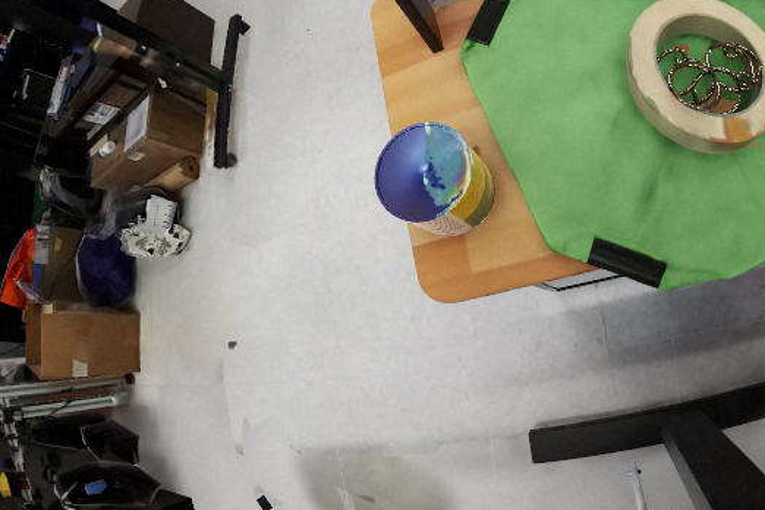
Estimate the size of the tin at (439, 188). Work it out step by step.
True size ≈ 8.2 cm
Endpoints: (390, 139), (477, 226)
Size in pixels = √((477 - 390)² + (226 - 139)²) = 123 px
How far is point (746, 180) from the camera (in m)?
0.225
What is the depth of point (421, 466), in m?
0.907
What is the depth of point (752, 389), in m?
0.640
